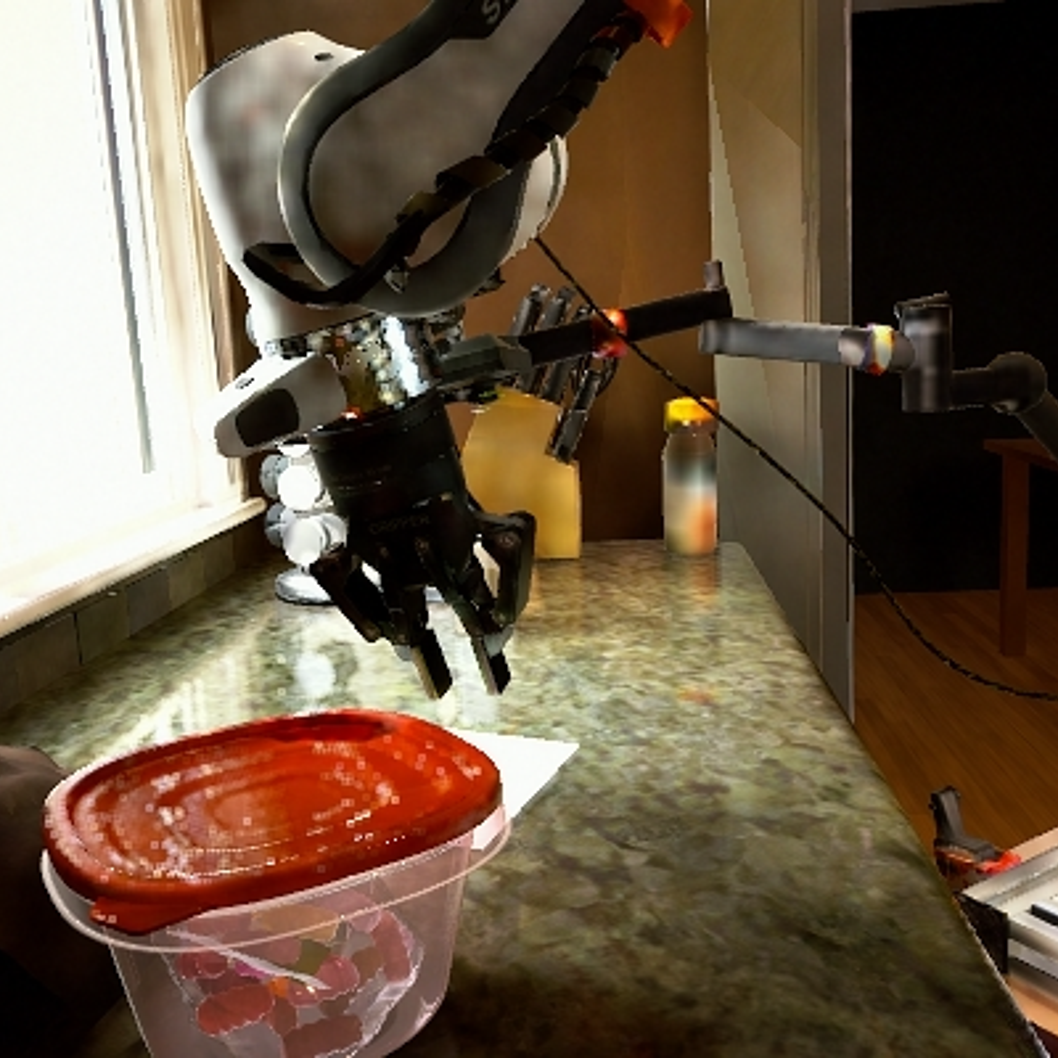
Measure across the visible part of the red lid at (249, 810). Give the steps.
Real size: about 15.9 cm
Opposite edges: (53, 866), (475, 747)
Apparent size = sqrt((475 - 53)^2 + (866 - 747)^2) = 438 px
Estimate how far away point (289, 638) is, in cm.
102.8
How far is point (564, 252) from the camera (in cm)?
139.1
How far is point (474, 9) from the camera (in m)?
0.404
